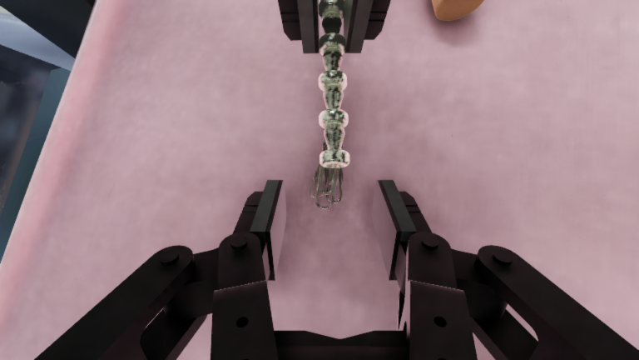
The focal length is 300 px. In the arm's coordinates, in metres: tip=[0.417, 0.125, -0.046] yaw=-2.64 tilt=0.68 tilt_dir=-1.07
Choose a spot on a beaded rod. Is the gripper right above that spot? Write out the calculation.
Beaded rod: at (333, 82)
Where the gripper would land: (328, 208)
Gap right in the picture ≈ 0.001 m
Gap up in the picture ≈ 0.045 m
Picture right, in the arm's axes = (cos(yaw), sin(yaw)) = (cos(-2.64), sin(-2.64)) = (-0.877, -0.481)
Picture up, in the arm's axes = (-sin(yaw), cos(yaw)) = (0.481, -0.877)
Move = gap right · picture right + gap up · picture up = 0.001 · (-0.877, -0.481) + 0.045 · (0.481, -0.877) = (0.021, -0.040) m
Target = tip + move = (0.417, 0.125) + (0.021, -0.040) = (0.438, 0.085) m
Distance to move = √(0.021² + (-0.040)²) = 0.045 m
Lined up (within 0.02 m)? 0.045 ≥ 0.02, so no
